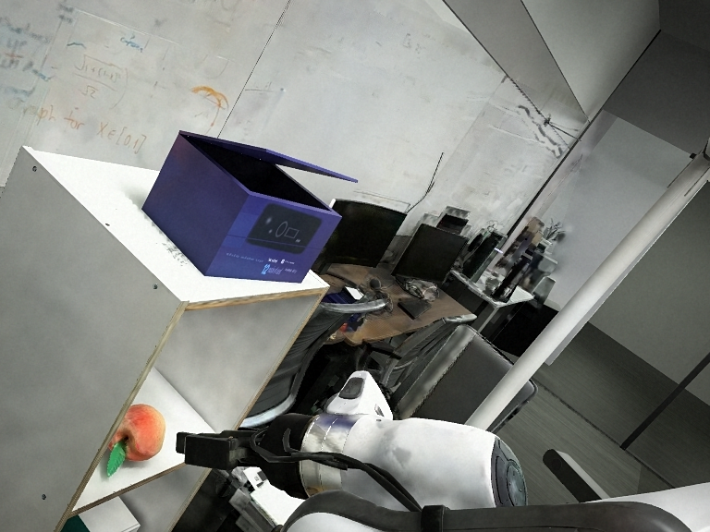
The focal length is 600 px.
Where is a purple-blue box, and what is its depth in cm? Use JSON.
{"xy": [224, 225], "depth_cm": 62.5}
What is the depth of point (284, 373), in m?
2.235
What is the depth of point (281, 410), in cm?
225.6
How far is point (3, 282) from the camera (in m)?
0.710
